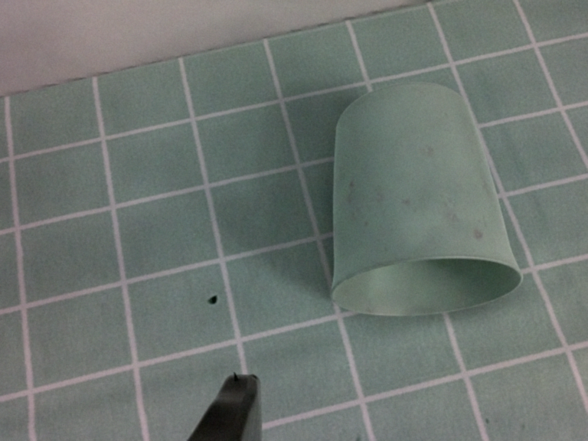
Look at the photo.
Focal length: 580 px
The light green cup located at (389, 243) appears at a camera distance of 8.1 inches.
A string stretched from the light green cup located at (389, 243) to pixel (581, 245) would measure 4.9 inches.
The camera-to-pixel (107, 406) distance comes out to 10.0 inches.
